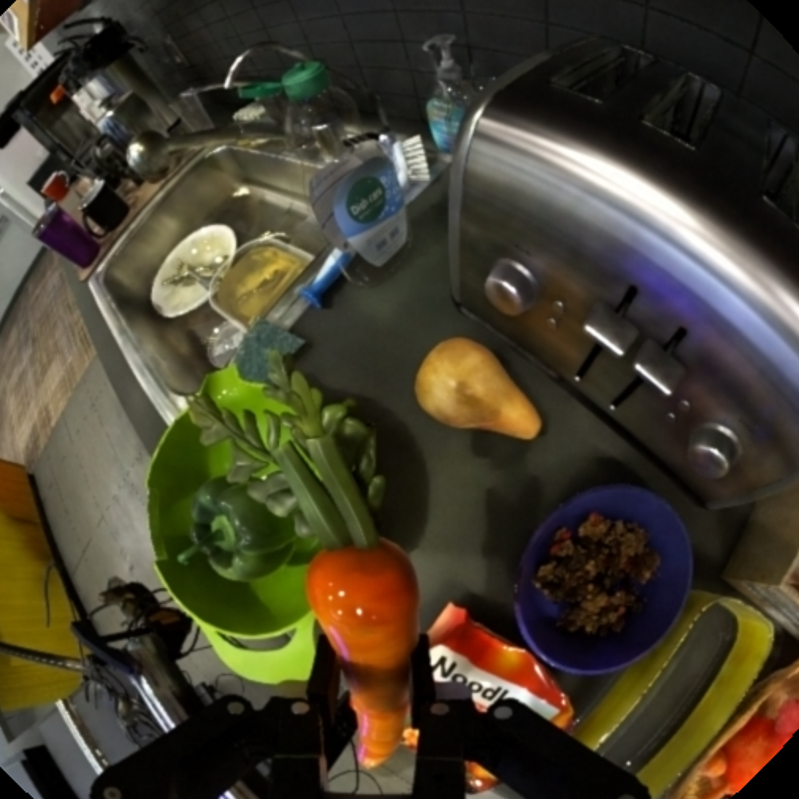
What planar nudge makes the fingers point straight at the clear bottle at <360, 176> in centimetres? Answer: 1.3 centimetres to the left, 27.1 centimetres up.
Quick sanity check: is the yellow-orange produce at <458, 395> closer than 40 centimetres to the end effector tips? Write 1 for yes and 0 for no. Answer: 1
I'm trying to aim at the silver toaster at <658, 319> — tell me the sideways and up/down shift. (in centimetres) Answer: 14.3 centimetres to the right, 14.1 centimetres up.
